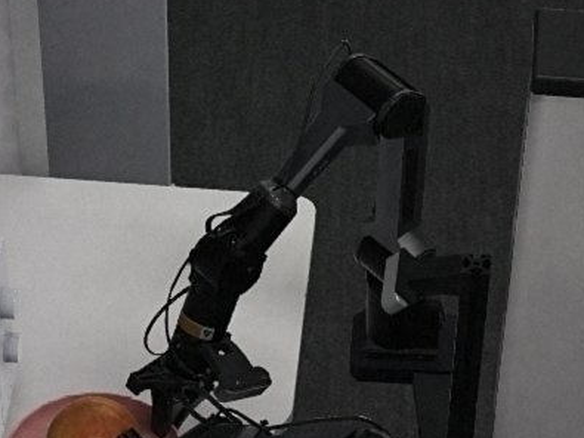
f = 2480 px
Tell me the distance from the viewpoint to the spot at column 355, row 224. 4.39 m
the spot at column 388, row 299 vs the spot at column 86, row 170, which is further away The spot at column 86, row 170
From the viewpoint of this shot, is the spot at column 457, row 54 under 10 m away? Yes
Can you see whether the spot at column 583, row 52 or the spot at column 284, row 86 is farther from the camera? The spot at column 284, row 86
